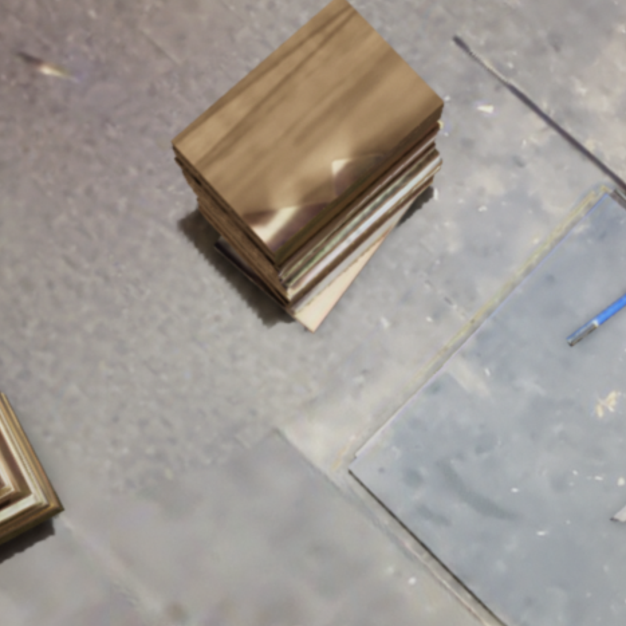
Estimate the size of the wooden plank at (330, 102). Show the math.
Actual size ≈ 16.6 cm
Opposite edges: (221, 199), (392, 48)
Size in the image = √((392 − 221)² + (199 − 48)²) = 228 px
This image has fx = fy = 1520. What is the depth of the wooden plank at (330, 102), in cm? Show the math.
Depth = focal length × actual size ÷ size in the image = 1520 × 16.6 ÷ 228 = 110.7 cm
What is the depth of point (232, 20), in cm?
134.3
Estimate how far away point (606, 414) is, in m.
1.268
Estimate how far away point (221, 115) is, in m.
1.098
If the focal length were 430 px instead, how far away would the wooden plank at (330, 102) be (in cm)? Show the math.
Depth = focal length × actual size ÷ size in the image = 430 × 16.6 ÷ 228 = 31.3 cm
